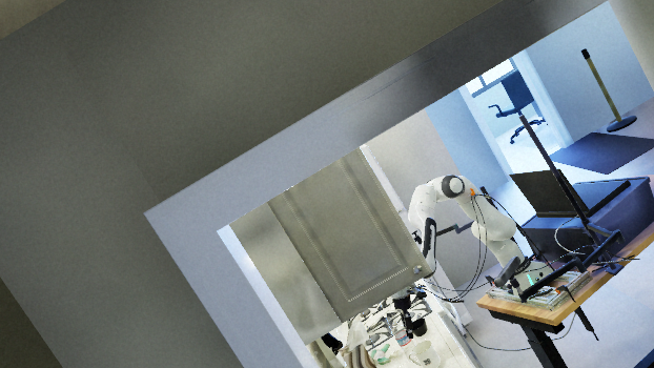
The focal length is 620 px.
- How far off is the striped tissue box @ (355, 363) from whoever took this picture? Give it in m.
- 2.81 m
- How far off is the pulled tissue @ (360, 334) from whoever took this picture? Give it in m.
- 2.85 m
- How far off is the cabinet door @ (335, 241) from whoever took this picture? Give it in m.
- 2.18 m
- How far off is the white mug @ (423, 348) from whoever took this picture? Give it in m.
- 2.59 m
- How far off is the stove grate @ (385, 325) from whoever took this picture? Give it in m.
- 3.20 m
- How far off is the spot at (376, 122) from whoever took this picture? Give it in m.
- 0.99 m
